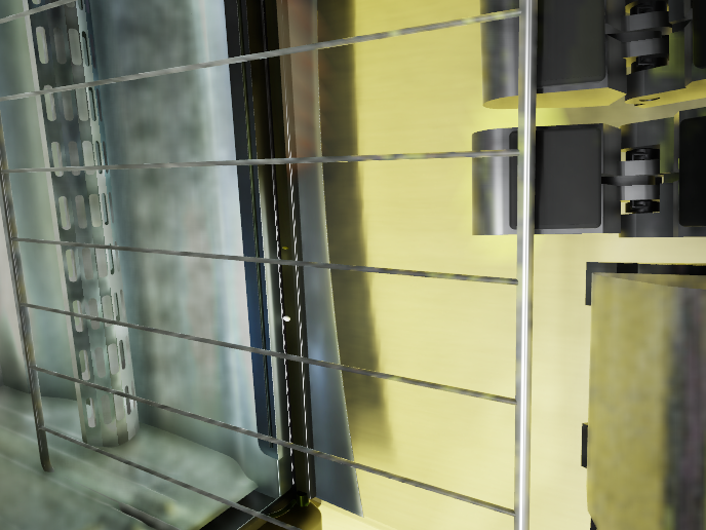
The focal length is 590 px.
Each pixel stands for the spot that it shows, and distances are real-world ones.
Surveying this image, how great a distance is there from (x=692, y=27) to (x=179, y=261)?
0.203 meters

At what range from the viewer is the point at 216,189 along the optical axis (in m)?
0.228

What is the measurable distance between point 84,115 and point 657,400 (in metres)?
0.257

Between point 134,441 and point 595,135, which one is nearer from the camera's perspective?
point 595,135

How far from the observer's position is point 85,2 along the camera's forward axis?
9.69 inches

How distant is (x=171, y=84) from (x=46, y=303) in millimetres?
154

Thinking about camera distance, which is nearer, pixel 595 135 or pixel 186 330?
pixel 595 135

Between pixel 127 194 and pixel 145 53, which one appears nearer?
pixel 145 53

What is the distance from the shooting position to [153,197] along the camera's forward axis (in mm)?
257

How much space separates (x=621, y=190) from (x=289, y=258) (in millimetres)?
119

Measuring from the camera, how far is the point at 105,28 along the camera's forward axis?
255 millimetres

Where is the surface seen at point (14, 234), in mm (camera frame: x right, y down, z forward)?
(-131, -12, 229)

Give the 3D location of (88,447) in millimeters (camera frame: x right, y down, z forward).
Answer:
(-100, 69, 224)

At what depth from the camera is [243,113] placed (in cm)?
20.4

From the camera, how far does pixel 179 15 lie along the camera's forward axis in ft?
0.745

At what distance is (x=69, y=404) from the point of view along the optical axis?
0.320 metres

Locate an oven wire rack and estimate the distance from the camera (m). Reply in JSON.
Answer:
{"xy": [525, 245], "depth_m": 0.119}

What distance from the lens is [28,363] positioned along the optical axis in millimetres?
238
